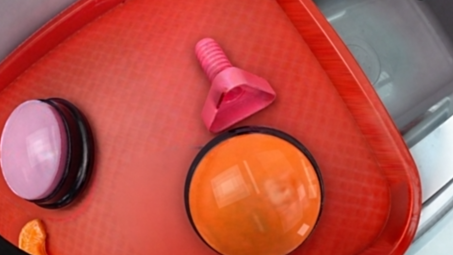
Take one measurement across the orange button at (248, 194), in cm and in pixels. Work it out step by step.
Physical size ≈ 7.8 cm
Edges: (183, 194), (324, 194)
Size in the image = 324 - 183 = 141 px
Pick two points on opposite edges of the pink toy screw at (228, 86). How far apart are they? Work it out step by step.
Physical size ≈ 6.0 cm
Edges: (202, 39), (245, 117)
Size in the image = √((245 - 202)² + (117 - 39)²) = 89 px
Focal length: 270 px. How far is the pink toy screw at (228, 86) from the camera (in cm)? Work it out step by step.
Depth = focal length · physical size / size in the image = 270 · 6.0 / 89 = 18.2 cm
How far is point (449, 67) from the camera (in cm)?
25.5
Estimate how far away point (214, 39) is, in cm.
19.1
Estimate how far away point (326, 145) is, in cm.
17.4
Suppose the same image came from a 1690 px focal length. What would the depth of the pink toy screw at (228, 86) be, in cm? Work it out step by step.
Depth = focal length · physical size / size in the image = 1690 · 6.0 / 89 = 113.9 cm
